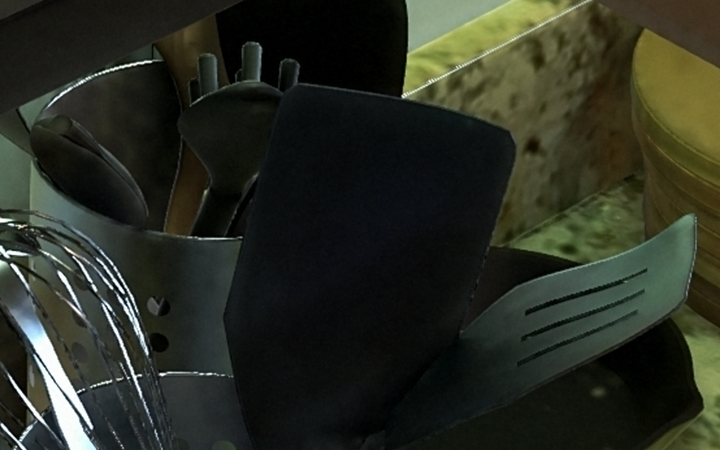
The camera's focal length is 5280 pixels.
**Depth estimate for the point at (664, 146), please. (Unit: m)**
2.05 m

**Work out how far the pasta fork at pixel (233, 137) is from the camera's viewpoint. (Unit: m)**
1.73 m

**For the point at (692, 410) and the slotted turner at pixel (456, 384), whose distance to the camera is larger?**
the point at (692, 410)

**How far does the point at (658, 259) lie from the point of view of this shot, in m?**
1.67 m

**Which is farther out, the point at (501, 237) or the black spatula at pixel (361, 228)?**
the point at (501, 237)

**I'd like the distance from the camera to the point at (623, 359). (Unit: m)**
2.04 m

